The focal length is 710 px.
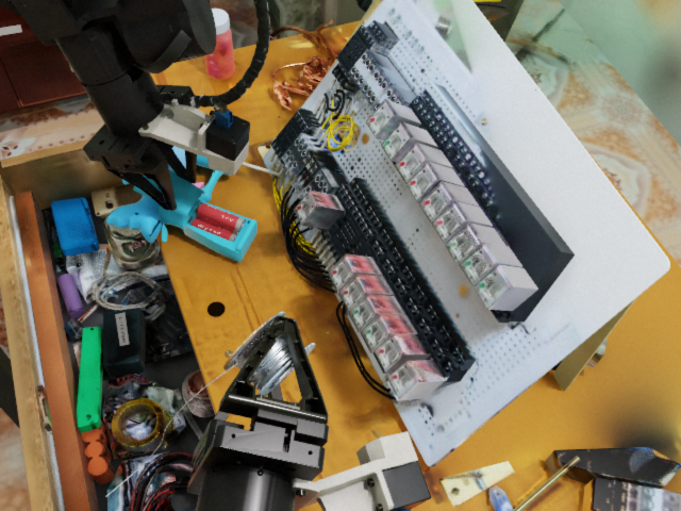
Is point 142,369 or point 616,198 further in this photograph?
point 142,369

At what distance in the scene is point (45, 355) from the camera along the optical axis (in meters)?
0.78

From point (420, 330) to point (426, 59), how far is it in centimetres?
25.6

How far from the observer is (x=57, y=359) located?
0.78m

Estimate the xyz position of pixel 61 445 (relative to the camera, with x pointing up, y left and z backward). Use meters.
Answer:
(-0.194, 0.286, -0.729)

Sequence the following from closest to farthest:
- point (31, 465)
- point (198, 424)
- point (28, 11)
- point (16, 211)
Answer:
point (28, 11), point (31, 465), point (198, 424), point (16, 211)

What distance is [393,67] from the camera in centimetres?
69.7

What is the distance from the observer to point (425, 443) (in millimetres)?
637

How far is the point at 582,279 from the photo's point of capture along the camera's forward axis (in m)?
0.55

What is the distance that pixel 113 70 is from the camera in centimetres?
59.8

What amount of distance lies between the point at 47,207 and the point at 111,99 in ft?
1.30

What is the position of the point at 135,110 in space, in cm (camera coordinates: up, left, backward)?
(12.8, 18.0, -62.7)

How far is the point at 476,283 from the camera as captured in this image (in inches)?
21.46

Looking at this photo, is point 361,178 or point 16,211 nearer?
point 361,178

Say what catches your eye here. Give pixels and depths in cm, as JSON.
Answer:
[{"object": "black adapter", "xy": [119, 341], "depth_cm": 79.8}, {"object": "white relay panel", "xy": [450, 319], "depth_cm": 62.7}, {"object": "blue toy dolphin", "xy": [137, 216], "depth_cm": 74.1}, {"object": "green bar", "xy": [93, 350], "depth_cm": 81.0}, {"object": "blue power bank", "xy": [73, 223], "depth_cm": 91.3}]

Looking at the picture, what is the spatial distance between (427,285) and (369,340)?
7.6 cm

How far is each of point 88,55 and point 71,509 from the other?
1.406 feet

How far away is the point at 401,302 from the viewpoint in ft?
2.10
